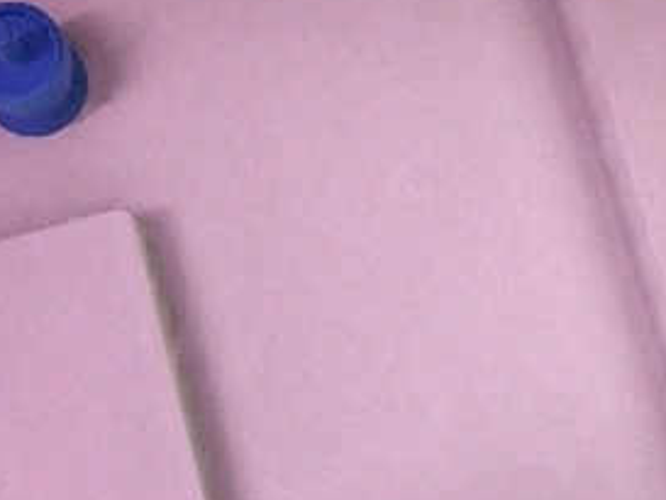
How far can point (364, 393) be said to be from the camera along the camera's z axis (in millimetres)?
206

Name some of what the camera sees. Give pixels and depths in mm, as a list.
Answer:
- blue short cylinder (42, 103): 204 mm

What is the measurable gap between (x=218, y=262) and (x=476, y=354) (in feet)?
0.12

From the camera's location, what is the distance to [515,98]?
21.4 cm

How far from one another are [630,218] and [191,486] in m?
0.07

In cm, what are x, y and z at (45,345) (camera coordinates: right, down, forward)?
(-3.7, 1.2, 19.9)

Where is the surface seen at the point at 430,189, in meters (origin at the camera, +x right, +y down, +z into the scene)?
(0.013, -0.008, 0.212)

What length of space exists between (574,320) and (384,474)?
33 millimetres

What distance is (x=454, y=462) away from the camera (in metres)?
0.20

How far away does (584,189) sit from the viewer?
0.21 m

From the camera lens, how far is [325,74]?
21.6cm

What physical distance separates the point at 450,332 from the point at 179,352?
0.04m

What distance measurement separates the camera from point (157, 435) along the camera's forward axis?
19.6 cm

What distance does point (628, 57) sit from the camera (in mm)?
200

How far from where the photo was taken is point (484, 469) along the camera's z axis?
0.666ft
